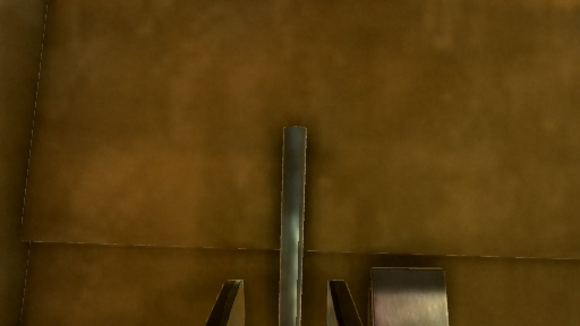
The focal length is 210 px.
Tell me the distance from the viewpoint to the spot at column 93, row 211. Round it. 10cm
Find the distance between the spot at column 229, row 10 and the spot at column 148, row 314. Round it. 15cm
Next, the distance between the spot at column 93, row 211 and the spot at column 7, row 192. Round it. 4cm
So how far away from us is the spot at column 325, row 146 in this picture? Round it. 10cm
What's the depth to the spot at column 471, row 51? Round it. 10cm
